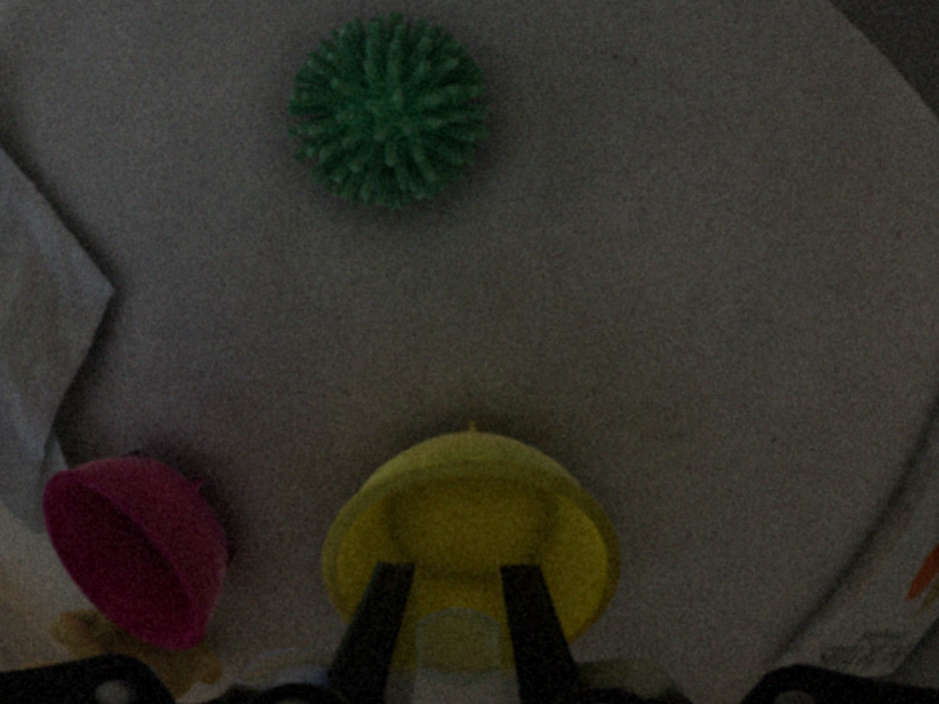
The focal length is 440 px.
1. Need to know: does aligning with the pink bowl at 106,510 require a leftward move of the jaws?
yes
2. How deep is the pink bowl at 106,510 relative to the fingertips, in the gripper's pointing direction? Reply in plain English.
The approach depth from the fingertips to the pink bowl at 106,510 is about 2.9 cm.
